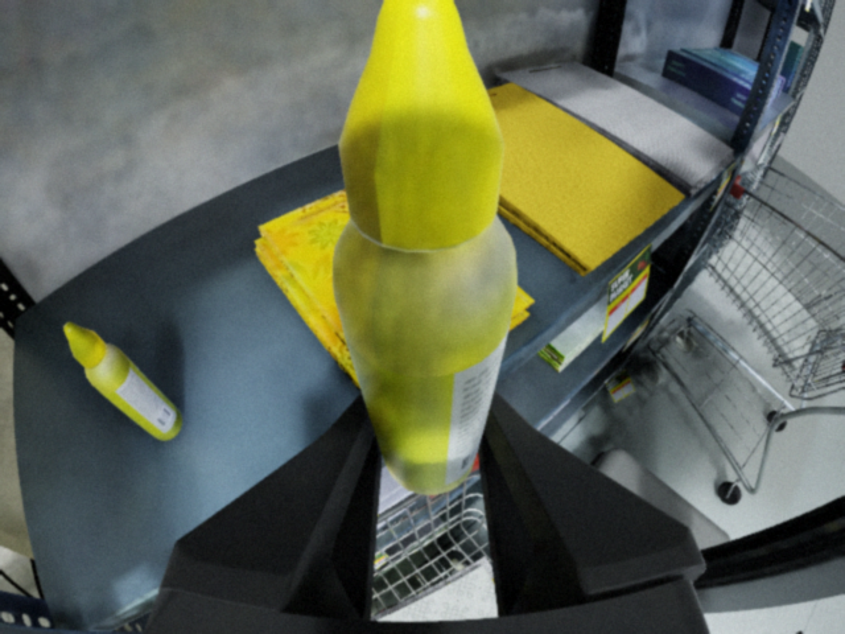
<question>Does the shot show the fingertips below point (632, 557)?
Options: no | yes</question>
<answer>no</answer>
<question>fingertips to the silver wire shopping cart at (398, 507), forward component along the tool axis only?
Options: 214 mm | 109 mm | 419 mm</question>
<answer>109 mm</answer>
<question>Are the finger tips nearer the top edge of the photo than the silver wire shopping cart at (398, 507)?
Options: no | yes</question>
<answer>yes</answer>
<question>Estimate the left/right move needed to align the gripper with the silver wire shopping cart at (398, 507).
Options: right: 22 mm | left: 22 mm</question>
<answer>left: 22 mm</answer>
